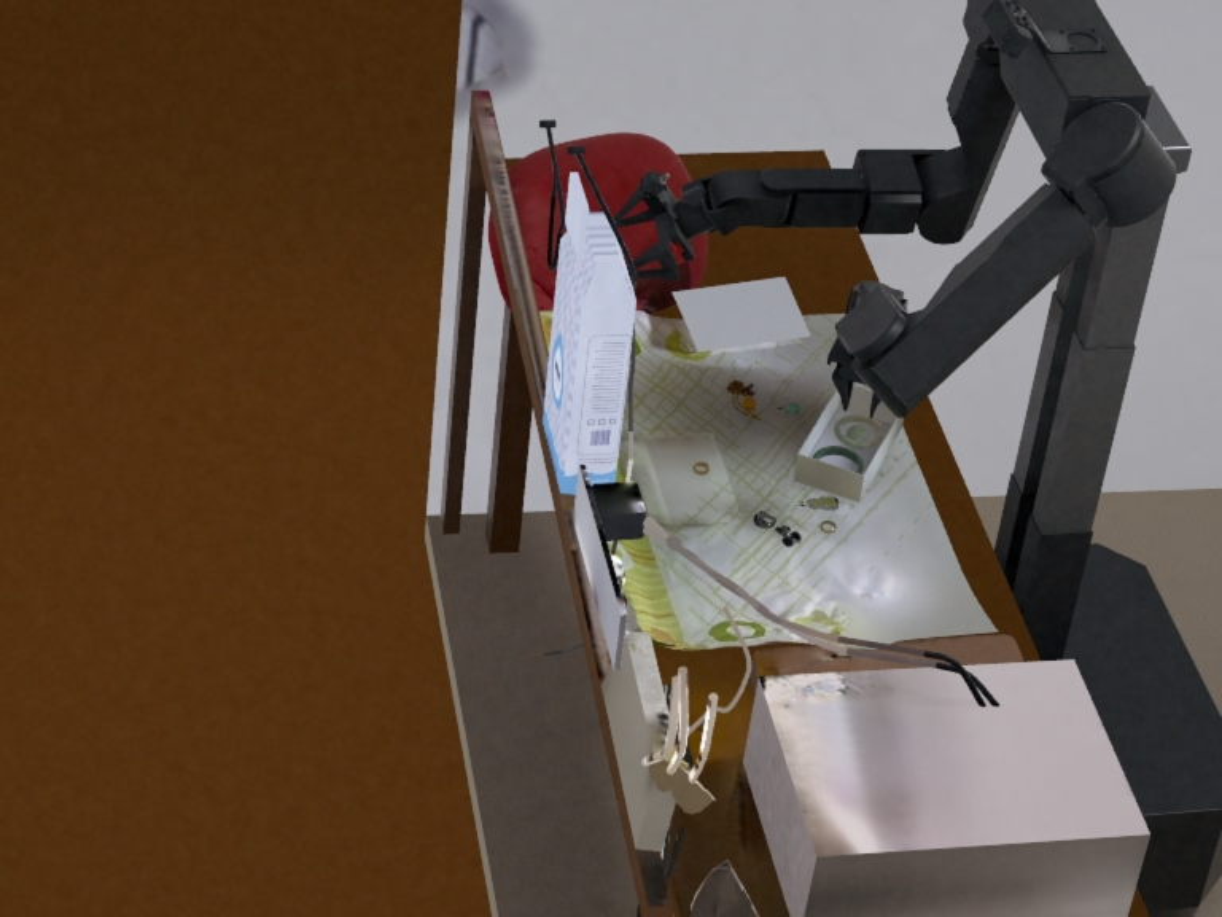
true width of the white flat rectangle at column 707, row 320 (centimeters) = 9
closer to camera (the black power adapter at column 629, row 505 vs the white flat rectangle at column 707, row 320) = black power adapter
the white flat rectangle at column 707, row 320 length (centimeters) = 17
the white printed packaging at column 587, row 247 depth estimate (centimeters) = 387
